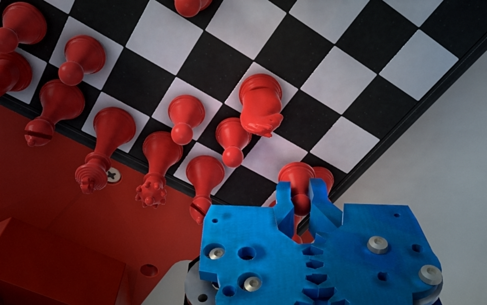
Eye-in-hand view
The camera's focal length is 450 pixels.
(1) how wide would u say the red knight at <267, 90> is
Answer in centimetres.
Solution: 1.4
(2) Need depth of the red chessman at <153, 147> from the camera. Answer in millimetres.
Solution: 184
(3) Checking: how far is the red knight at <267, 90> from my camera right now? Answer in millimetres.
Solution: 170
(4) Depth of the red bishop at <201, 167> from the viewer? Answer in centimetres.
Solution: 19.2
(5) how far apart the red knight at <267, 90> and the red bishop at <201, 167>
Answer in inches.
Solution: 1.8
